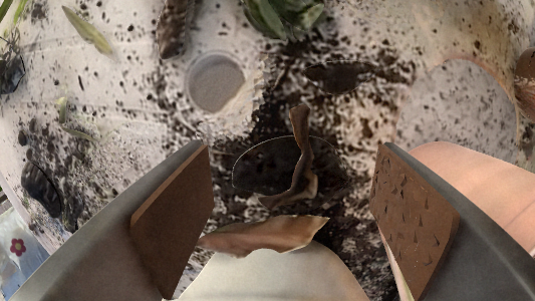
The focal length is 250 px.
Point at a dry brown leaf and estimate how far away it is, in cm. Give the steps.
Location: (301, 231)
Edge pixels: (199, 248), (321, 227)
Apparent size = √((321 − 199)² + (248 − 227)²) = 124 px
True size ≈ 9.0 cm
Distance from the camera = focal length × true size / apparent size = 250 × 9.0 / 124 = 18.1 cm
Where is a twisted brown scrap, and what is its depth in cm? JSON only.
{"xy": [302, 172], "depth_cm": 17.9}
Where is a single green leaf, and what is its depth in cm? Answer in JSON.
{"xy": [84, 28], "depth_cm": 13.6}
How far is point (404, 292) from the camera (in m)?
0.118
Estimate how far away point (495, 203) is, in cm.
8.0
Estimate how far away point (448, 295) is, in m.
0.041
